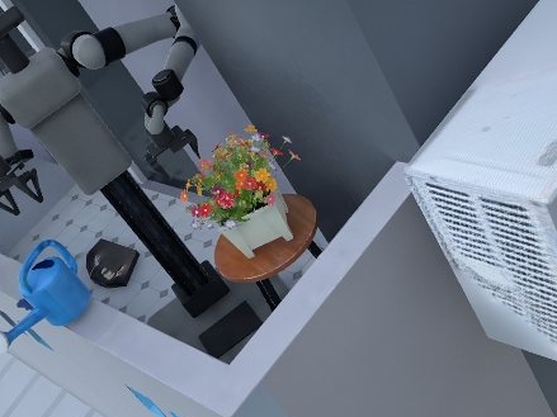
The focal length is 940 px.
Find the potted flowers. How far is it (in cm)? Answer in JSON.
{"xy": [251, 202], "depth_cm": 233.3}
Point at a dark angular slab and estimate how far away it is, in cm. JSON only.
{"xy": [108, 271], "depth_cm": 394.1}
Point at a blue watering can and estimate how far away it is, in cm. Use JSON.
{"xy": [57, 299], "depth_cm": 231.0}
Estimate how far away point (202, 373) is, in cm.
200.1
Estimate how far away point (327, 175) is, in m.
2.479
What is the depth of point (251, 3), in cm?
207.2
